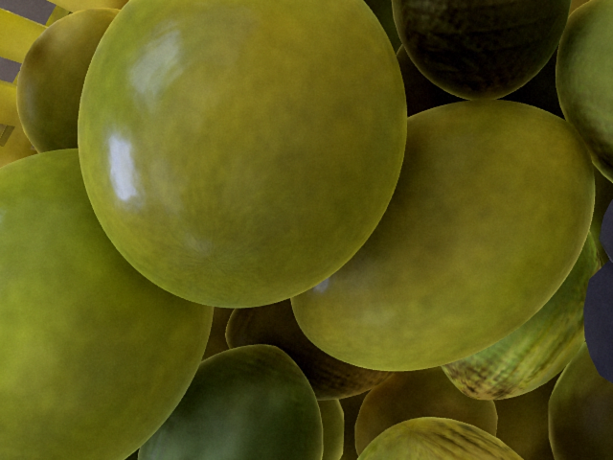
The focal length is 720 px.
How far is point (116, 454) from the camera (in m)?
0.130
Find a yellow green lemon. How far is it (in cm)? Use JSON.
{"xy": [197, 114], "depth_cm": 9.2}
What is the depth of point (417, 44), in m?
0.146
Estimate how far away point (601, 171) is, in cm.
15.0
